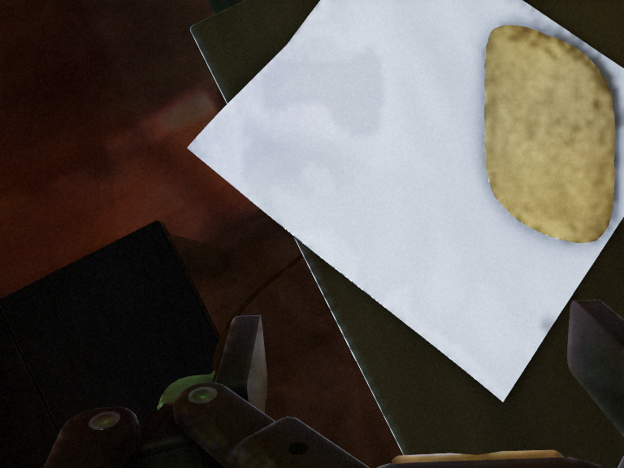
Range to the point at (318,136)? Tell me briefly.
The estimated depth of the point at (318,136) from the camera is 27.4cm.
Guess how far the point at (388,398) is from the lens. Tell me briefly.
The camera is separated from the point at (388,398) by 27.3cm.
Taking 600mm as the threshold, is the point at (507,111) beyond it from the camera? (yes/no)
no
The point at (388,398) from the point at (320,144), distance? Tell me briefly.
The point at (388,398) and the point at (320,144) are 12.5cm apart.
